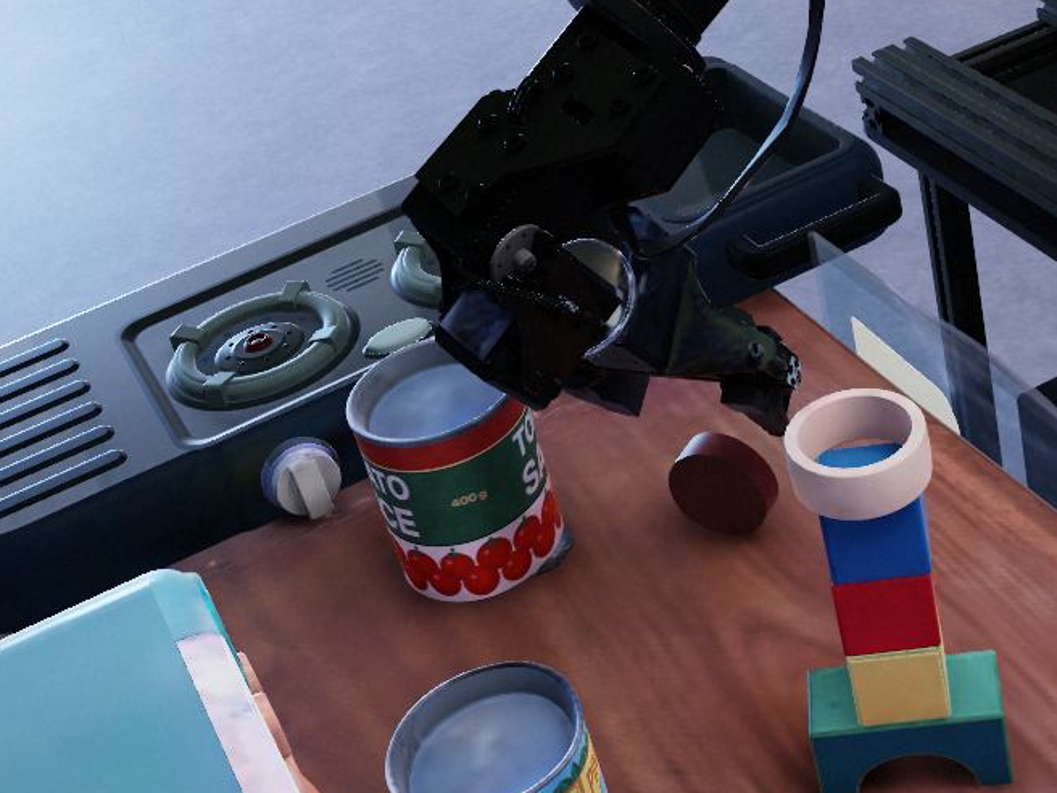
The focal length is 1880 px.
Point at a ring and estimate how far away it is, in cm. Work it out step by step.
Pixel: (901, 423)
Endpoints: (788, 468), (929, 440)
Size in pixels = sqrt((929 - 788)^2 + (468 - 440)^2) = 144 px
Physical size ≈ 4.1 cm
Depth = focal length * physical size / size in pixels = 1880 * 4.1 / 144 = 53.5 cm
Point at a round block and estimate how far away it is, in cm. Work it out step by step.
Pixel: (725, 495)
Endpoints: (680, 456), (768, 515)
Size in pixels = sqrt((768 - 680)^2 + (515 - 456)^2) = 106 px
Physical size ≈ 4.0 cm
Depth = focal length * physical size / size in pixels = 1880 * 4.0 / 106 = 70.9 cm
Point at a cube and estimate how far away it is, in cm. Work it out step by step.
Pixel: (896, 677)
Endpoints: (852, 693), (947, 675)
Size in pixels = sqrt((947 - 852)^2 + (693 - 675)^2) = 97 px
Physical size ≈ 3.0 cm
Depth = focal length * physical size / size in pixels = 1880 * 3.0 / 97 = 58.1 cm
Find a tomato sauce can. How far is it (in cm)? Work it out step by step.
Pixel: (424, 469)
Endpoints: (412, 343), (504, 592)
Size in pixels = sqrt((504 - 412)^2 + (592 - 343)^2) = 265 px
Physical size ≈ 10.4 cm
Depth = focal length * physical size / size in pixels = 1880 * 10.4 / 265 = 73.8 cm
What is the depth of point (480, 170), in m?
0.540
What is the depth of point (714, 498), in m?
0.721
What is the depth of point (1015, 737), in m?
0.613
